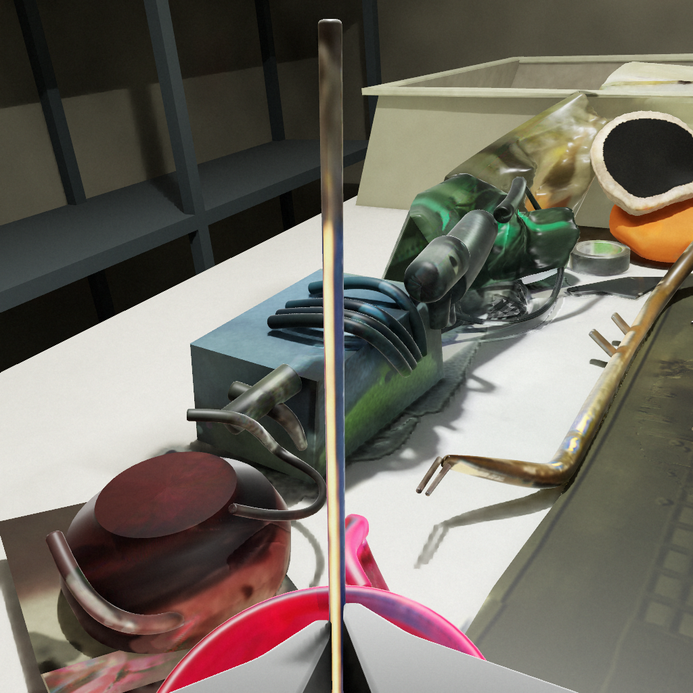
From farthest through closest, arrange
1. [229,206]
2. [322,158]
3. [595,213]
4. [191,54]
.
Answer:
[191,54] > [229,206] > [595,213] > [322,158]

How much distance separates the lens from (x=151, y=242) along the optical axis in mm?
1260

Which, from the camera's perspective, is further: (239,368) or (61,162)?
(61,162)

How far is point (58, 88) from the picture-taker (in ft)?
4.862

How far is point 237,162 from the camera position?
6.046ft

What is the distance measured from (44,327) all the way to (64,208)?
0.906 feet

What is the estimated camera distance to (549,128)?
2.441ft

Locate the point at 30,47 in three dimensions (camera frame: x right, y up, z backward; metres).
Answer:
(-0.656, 0.619, -1.387)

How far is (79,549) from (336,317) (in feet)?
0.844

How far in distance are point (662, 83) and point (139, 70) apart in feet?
4.350

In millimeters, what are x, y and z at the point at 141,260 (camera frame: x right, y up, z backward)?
(-540, 226, -1766)

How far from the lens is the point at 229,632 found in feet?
0.621

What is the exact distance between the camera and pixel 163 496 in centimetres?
30.2

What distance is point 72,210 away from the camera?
1.475 m

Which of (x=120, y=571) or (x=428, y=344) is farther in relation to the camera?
(x=428, y=344)

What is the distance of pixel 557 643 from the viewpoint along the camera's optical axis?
29.6 cm

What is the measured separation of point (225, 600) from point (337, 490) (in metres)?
0.209
